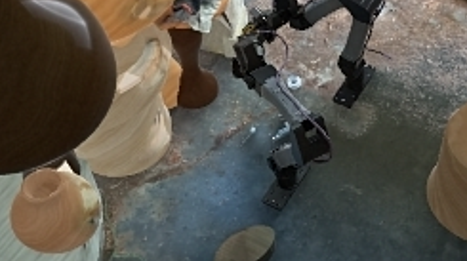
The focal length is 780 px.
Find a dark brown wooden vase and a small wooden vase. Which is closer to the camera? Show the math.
Dark brown wooden vase: pixel (14, 96), depth ≈ 170.7 cm
Small wooden vase: pixel (69, 200), depth ≈ 202.5 cm
Compare the depths: 170.7 < 202.5
Closer to the camera: dark brown wooden vase
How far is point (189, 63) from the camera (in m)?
2.55
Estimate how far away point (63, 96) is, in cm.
175.7
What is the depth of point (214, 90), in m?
2.65
